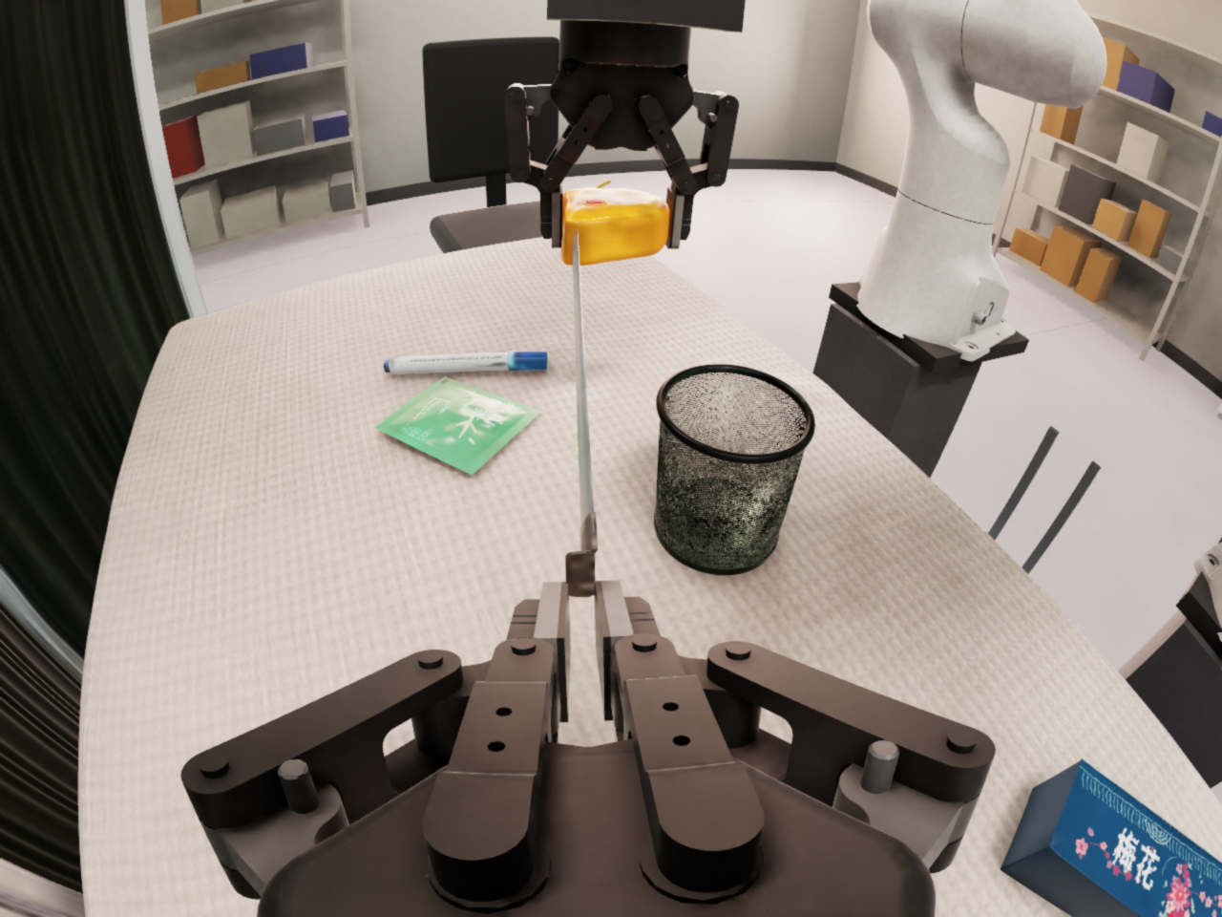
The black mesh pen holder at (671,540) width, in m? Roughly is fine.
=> About 0.08m.
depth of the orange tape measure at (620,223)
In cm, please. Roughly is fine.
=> That's 32cm.
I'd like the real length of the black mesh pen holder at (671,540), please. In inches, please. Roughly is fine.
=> Maybe 5in.
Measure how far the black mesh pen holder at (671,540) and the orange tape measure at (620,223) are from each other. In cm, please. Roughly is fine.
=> About 19cm, straight-line.
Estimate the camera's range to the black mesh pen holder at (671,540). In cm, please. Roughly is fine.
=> Looks like 35cm.
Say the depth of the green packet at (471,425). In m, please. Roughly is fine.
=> Around 0.42m.
